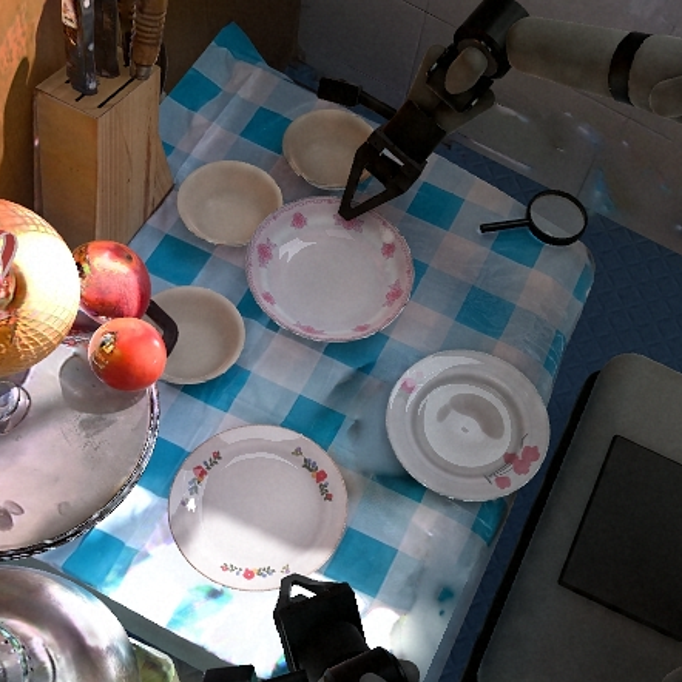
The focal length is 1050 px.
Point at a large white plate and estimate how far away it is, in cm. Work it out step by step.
Position in the image: (462, 443)
Opposite edges: (385, 425), (548, 425)
Apparent span = 548 - 385 = 163 px
Actual span ~ 17.5 cm
Depth = focal length * actual span / apparent span = 1050 * 17.5 / 163 = 112.7 cm
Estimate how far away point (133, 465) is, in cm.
95.0
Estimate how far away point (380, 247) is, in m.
1.157
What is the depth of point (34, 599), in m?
0.856
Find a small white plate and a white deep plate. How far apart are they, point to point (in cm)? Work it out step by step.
Small white plate: at (273, 502), depth ~ 104.0 cm
White deep plate: at (360, 289), depth ~ 114.2 cm
Gap in the image plane ~ 23.2 cm
Depth gap = 114.2 - 104.0 = 10.2 cm
Straight-line distance = sqrt(gap in the image plane**2 + depth gap**2) = sqrt(23.2**2 + 10.2**2) = 25.3 cm
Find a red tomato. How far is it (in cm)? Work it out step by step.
Position in the image: (141, 363)
Opposite edges: (88, 354), (166, 354)
Apparent span = 166 - 88 = 78 px
Actual span ~ 6.8 cm
Depth = focal length * actual span / apparent span = 1050 * 6.8 / 78 = 91.5 cm
